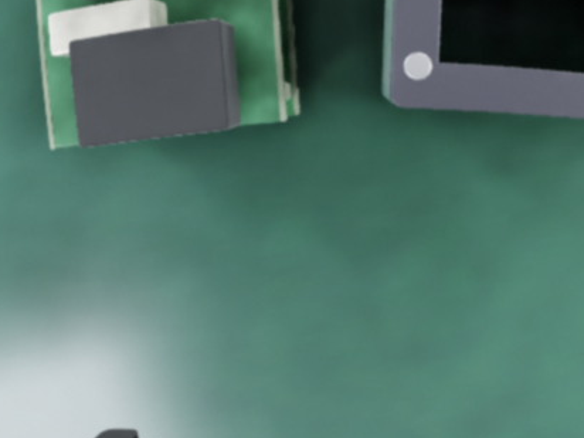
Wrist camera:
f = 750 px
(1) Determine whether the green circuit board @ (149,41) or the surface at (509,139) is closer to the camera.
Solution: The green circuit board @ (149,41)
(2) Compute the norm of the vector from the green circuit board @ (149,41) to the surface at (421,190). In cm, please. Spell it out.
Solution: Five centimetres
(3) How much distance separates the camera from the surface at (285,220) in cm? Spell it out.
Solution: Thirteen centimetres
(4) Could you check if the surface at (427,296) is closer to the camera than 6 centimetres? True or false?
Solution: False
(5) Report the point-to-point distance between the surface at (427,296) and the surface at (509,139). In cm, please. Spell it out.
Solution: Three centimetres
